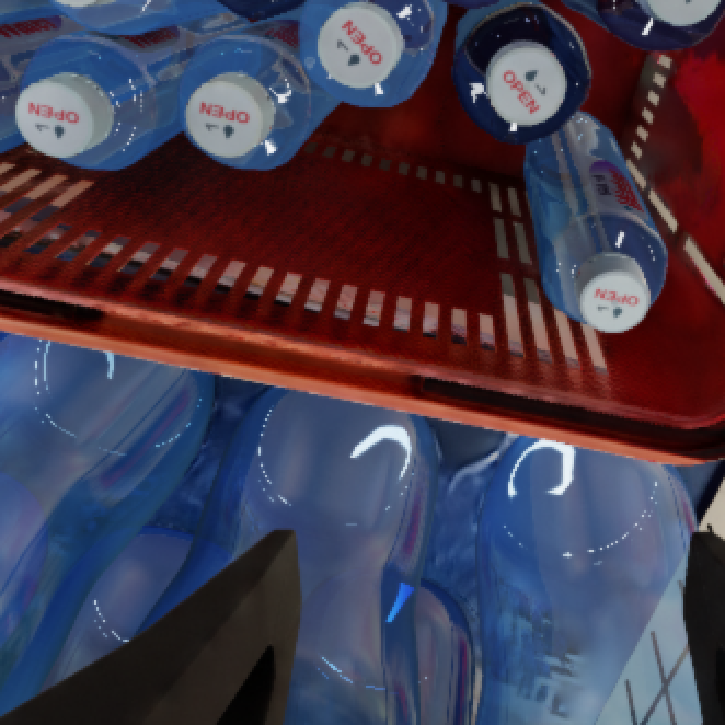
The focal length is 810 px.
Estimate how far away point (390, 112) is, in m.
0.560
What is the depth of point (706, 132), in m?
0.442
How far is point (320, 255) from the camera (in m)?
0.417
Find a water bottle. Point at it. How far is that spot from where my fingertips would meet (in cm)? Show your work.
Where the fingertips would meet: at (493, 567), depth ≈ 11.2 cm
Water bottle: at (498, 73), depth ≈ 31.9 cm
Ahead = object depth − fingertip depth = 31.9 − 11.2 = 20.7 cm
Right of the fingertips ≈ 0.7 cm
Down from the fingertips ≈ -11.6 cm
Straight-line distance = √(ahead² + right² + down²) = √(20.7² + 0.7² + (-11.6)²) = 23.7 cm
